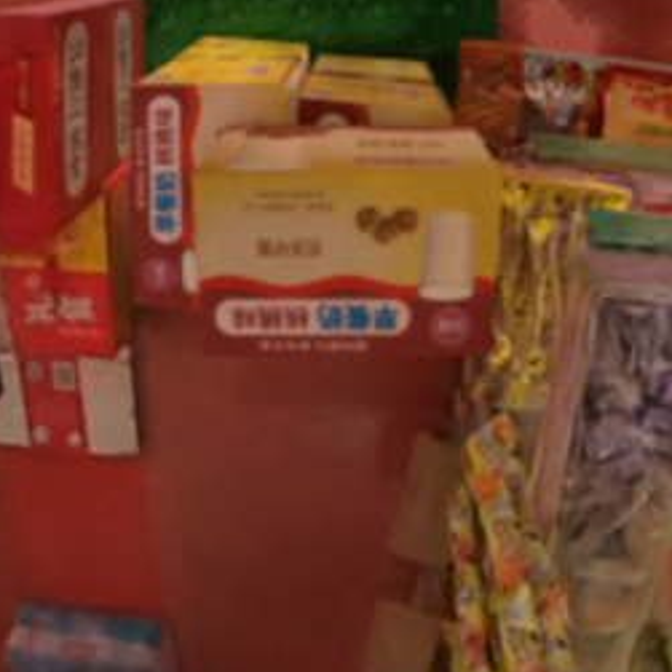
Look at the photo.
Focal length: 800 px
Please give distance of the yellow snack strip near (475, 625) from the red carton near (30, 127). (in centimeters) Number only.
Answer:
70.2
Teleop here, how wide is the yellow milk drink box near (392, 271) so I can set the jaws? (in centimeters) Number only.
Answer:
26.6
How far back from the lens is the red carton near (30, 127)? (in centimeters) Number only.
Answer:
85.4
